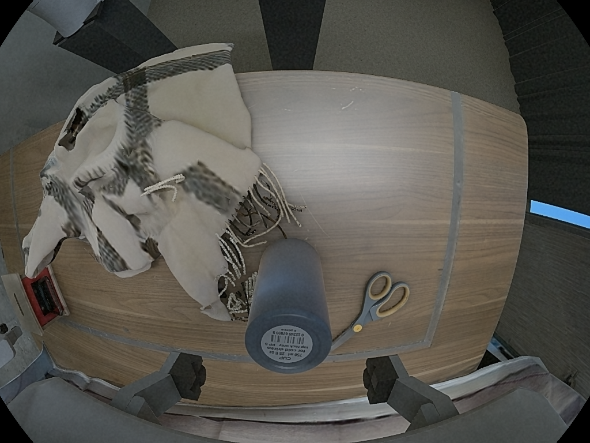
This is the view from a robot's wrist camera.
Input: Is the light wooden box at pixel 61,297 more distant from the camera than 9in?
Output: Yes.
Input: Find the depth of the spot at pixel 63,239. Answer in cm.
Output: 22.0cm.
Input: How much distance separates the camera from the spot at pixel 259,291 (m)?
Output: 0.210m.
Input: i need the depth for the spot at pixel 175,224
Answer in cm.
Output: 26.7cm.
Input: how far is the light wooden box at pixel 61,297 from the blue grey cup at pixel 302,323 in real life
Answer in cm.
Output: 61.1cm.
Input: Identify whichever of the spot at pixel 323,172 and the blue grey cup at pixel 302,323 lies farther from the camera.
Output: The spot at pixel 323,172.
